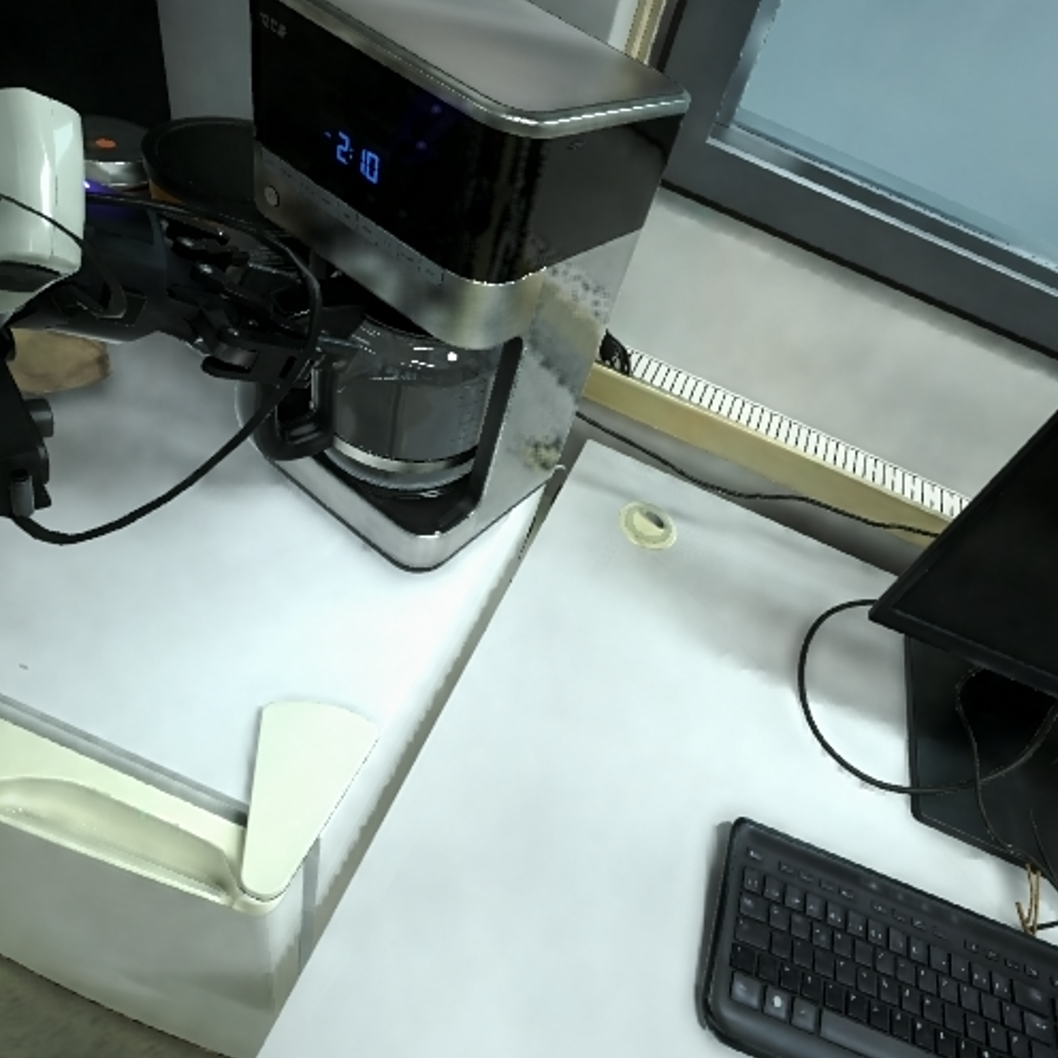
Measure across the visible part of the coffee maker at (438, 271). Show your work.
Physical size ≈ 24.9 cm
Edge pixels: (256, 205), (605, 333)
Apparent size = sqrt((605 - 256)^2 + (333 - 205)^2) = 372 px
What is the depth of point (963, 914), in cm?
61.2
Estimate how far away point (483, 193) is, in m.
0.345
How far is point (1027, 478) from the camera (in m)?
0.496
